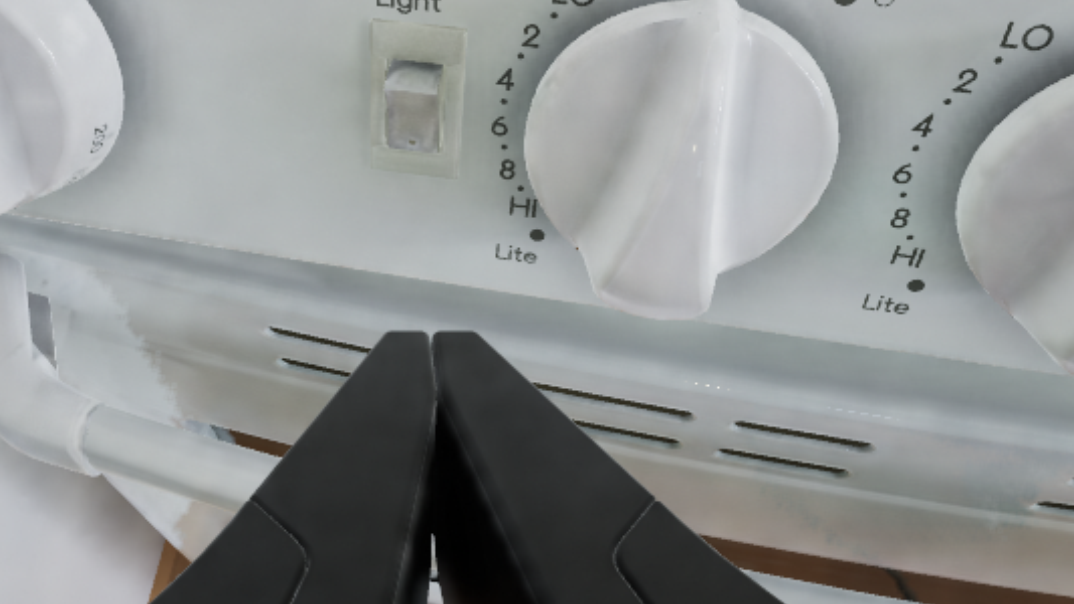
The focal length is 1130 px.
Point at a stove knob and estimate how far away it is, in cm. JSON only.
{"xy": [720, 143], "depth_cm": 16.8}
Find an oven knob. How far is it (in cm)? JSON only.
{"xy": [7, 115], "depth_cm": 20.5}
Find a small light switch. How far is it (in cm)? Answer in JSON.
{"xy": [418, 85], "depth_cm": 20.0}
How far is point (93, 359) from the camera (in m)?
0.360
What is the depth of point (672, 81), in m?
0.174
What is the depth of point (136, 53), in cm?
21.6
